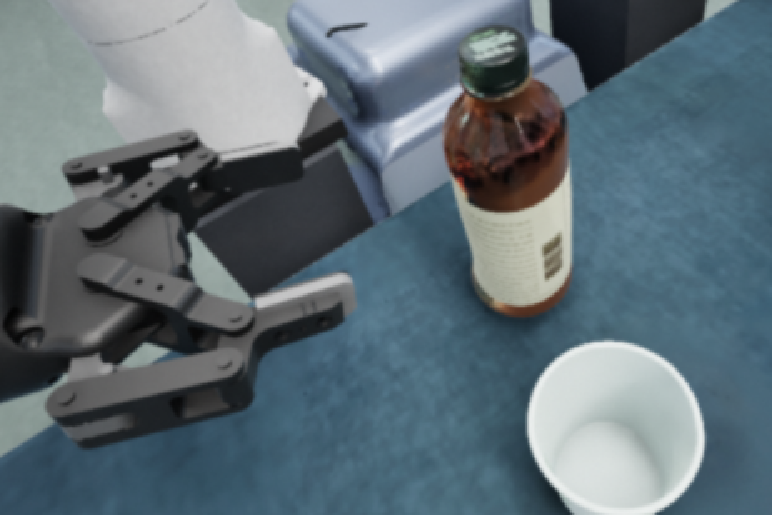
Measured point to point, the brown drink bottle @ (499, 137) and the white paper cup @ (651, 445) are 18.4 centimetres apart.
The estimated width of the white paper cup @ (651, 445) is 7.2 centimetres.
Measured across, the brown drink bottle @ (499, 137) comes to 6.0 centimetres.
